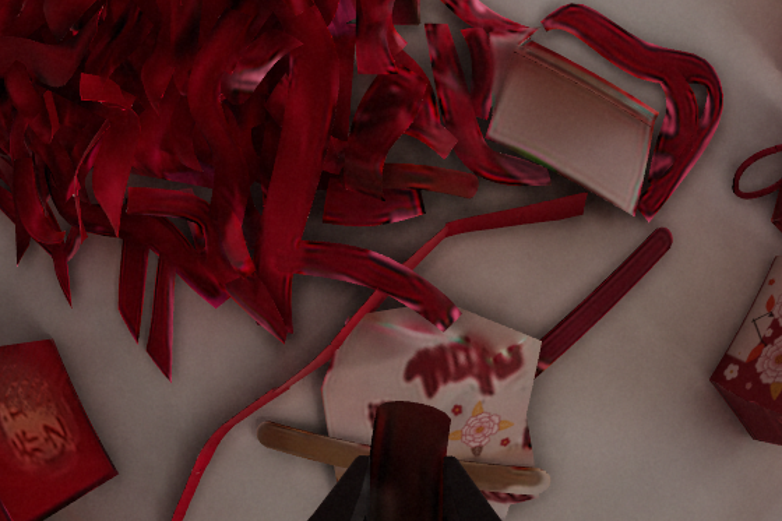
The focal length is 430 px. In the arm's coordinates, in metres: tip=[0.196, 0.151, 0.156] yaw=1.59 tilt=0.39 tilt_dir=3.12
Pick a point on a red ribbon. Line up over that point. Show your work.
Red ribbon: pixel (302, 133)
Where the gripper would land: (404, 390)
Error right in the image ≈ -0.044 m
Error up in the image ≈ 0.113 m
Image right, in the arm's axes = (cos(yaw), sin(yaw)) = (cos(1.59), sin(1.59)) = (-0.019, 1.000)
Image up, in the arm's axes = (-sin(yaw), cos(yaw)) = (-1.000, -0.019)
Move = error right · image right + error up · image up = -0.044 · (-0.019, 1.000) + 0.113 · (-1.000, -0.019) = (-0.112, -0.046) m
Goal = tip + move = (0.196, 0.151) + (-0.112, -0.046) = (0.084, 0.105) m
Length of the move = √((-0.112)² + (-0.046)²) = 0.121 m
Lined up to begin with (within 0.02 m)? 0.121 ≥ 0.02, so no
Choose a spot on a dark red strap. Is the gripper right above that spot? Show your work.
Dark red strap: pixel (662, 238)
Where the gripper would land: (404, 390)
Error right in the image ≈ 0.142 m
Error up in the image ≈ 0.077 m
Image right, in the arm's axes = (cos(yaw), sin(yaw)) = (cos(1.59), sin(1.59)) = (-0.019, 1.000)
Image up, in the arm's axes = (-sin(yaw), cos(yaw)) = (-1.000, -0.019)
Move = error right · image right + error up · image up = 0.142 · (-0.019, 1.000) + 0.077 · (-1.000, -0.019) = (-0.080, 0.141) m
Goal = tip + move = (0.196, 0.151) + (-0.080, 0.141) = (0.116, 0.292) m
Length of the move = √((-0.080)² + 0.141²) = 0.162 m
Lined up (within 0.02 m)? 0.162 ≥ 0.02, so no
